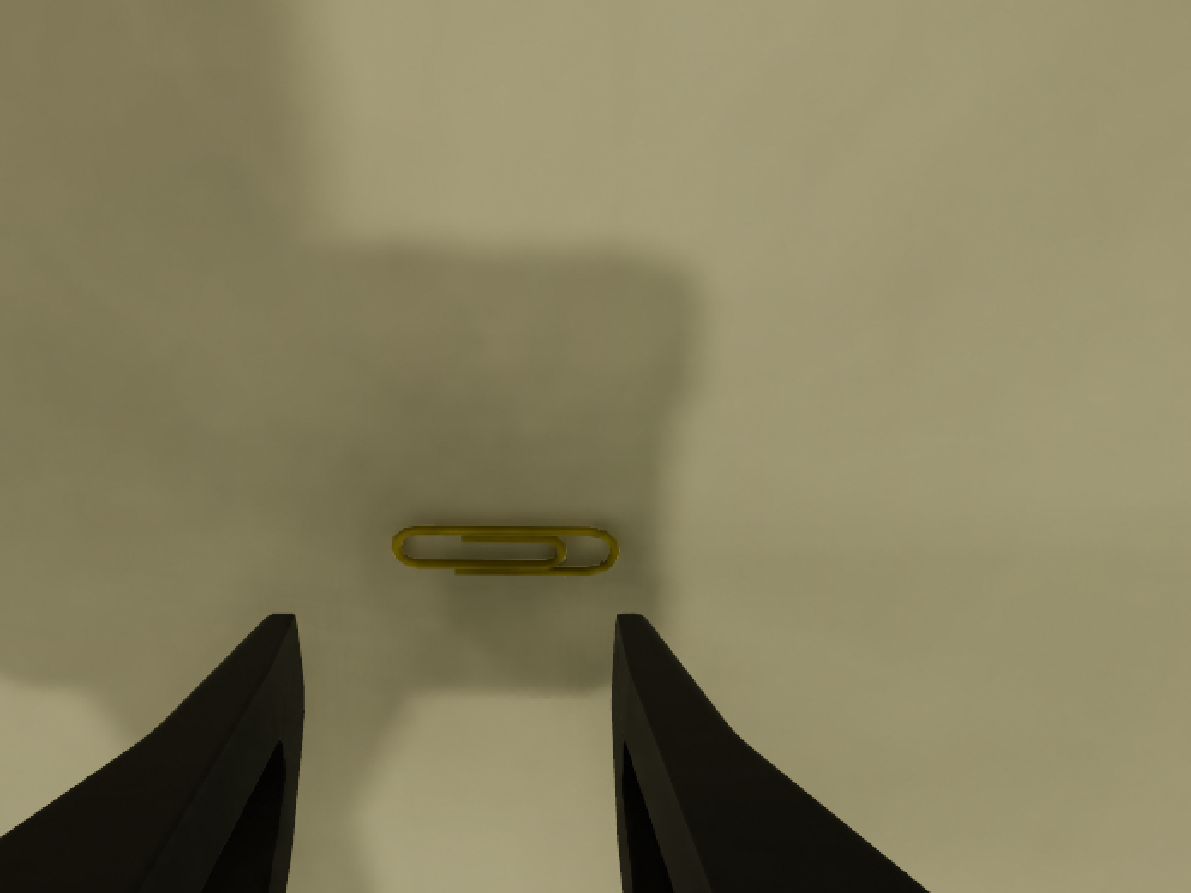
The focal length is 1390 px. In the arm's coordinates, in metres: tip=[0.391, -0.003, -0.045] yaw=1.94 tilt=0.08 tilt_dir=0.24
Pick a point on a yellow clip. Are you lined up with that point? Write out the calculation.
Yellow clip: at (502, 533)
Spot straight below the gripper: (463, 539)
Error right in the picture ≈ 0.005 m
Error up in the picture ≈ 0.001 m
Picture right, in the arm's axes = (cos(yaw), sin(yaw)) = (cos(1.94), sin(1.94)) = (-0.361, 0.933)
Picture up, in the arm's axes = (-sin(yaw), cos(yaw)) = (-0.933, -0.361)
Move = error right × picture right + error up × picture up = 0.005 × (-0.361, 0.933) + 0.001 × (-0.933, -0.361) = (-0.003, 0.004) m
New position = tip + move = (0.391, -0.003) + (-0.003, 0.004) = (0.388, 0.001) m
Distance to move = √((-0.003)² + 0.004²) = 0.005 m
Lined up (within 0.02 m)? 0.005 < 0.02, so yes
